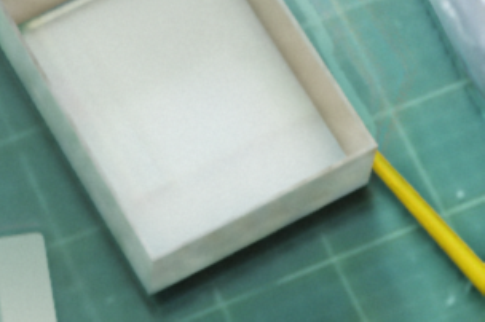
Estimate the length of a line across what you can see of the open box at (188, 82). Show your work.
True size: about 10.9 cm
Endpoints: (65, 156), (296, 19)
Size in the image = sqrt((296 - 65)^2 + (156 - 19)^2) = 269 px
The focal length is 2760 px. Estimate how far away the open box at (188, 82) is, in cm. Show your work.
Distance from the camera = focal length * true size / size in the image = 2760 * 10.9 / 269 = 111.8 cm
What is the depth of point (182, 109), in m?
1.150
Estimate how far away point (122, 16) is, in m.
1.169
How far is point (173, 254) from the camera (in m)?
1.086
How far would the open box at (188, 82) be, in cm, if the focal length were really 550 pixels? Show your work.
Distance from the camera = focal length * true size / size in the image = 550 * 10.9 / 269 = 22.3 cm
